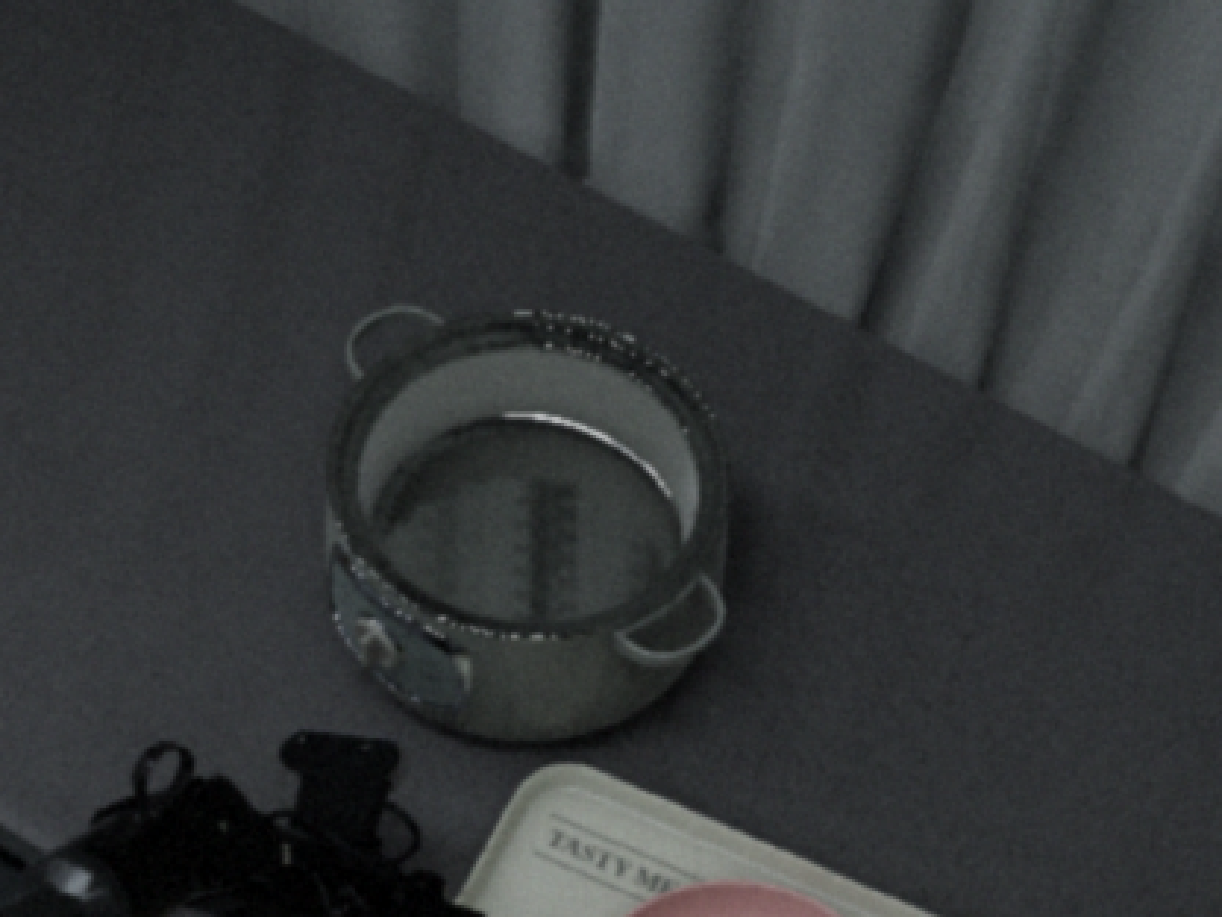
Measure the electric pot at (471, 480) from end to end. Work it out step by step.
True size ≈ 27.3 cm
Opposite edges: (518, 740), (535, 311)
Size in the image = √((535 − 518)² + (740 − 311)²) = 429 px
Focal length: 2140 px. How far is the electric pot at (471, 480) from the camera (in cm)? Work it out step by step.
Distance = focal length × true size ÷ size in the image = 2140 × 27.3 ÷ 429 = 136.2 cm
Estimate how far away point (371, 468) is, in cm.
132.8
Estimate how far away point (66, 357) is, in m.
1.468
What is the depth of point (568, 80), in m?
1.529
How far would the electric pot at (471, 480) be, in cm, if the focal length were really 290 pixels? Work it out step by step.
Distance = focal length × true size ÷ size in the image = 290 × 27.3 ÷ 429 = 18.5 cm
